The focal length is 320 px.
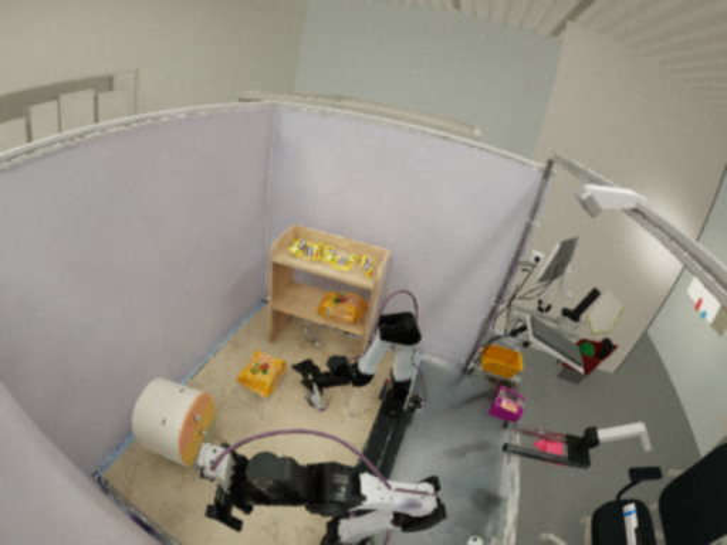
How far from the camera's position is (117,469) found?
2.263 ft

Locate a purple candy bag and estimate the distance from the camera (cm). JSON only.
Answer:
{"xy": [509, 399], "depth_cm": 117.1}

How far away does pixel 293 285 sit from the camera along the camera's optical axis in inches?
53.66

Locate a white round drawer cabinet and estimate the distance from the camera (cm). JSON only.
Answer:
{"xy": [183, 422], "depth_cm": 69.9}

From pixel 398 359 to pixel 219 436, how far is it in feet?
2.19

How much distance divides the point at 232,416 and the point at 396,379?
1.975 ft

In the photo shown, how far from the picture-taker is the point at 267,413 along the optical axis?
3.426 ft

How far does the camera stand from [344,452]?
0.97 m

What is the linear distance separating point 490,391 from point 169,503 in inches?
51.77

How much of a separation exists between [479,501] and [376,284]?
2.746 ft

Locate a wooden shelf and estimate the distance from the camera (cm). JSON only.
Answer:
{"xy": [283, 298], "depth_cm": 128.3}

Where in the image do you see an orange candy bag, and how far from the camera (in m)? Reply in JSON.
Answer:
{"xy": [261, 379], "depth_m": 1.096}

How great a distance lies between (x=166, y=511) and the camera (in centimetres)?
64.4

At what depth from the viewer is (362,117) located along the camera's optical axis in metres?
1.05

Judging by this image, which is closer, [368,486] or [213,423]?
[368,486]

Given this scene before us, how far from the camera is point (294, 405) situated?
3.610 ft

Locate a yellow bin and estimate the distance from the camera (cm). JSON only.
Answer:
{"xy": [504, 359], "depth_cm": 146.3}

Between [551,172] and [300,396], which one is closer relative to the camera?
[551,172]

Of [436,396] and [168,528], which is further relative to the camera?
[436,396]

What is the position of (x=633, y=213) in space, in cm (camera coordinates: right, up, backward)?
(42.1, 9.2, -37.4)

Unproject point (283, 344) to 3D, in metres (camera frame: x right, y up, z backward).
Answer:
(-0.347, -0.311, -1.349)

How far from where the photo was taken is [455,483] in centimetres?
91.0
